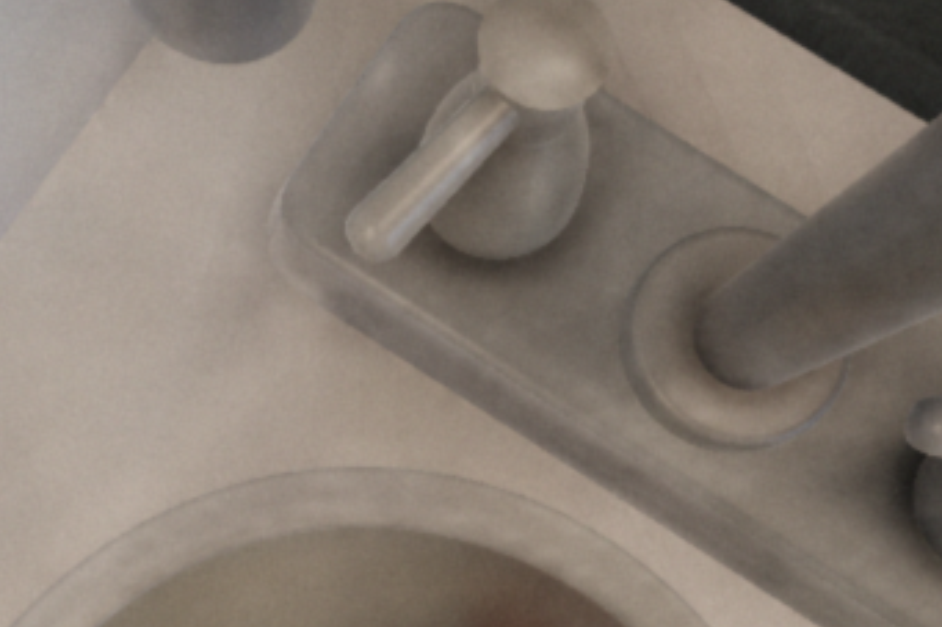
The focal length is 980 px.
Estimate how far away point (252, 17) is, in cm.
8.7
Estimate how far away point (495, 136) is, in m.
0.13
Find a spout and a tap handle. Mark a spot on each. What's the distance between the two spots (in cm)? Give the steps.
Spout: at (863, 272), depth ≈ 11.1 cm
Tap handle: at (534, 142), depth ≈ 13.4 cm
Offset in the image plane ≈ 4.0 cm
Depth offset = 13.4 - 11.1 = 2.3 cm
Total distance = √(offset in the image plane² + depth offset²) = √(4.0² + 2.3²) = 4.6 cm
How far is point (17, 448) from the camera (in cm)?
17.6
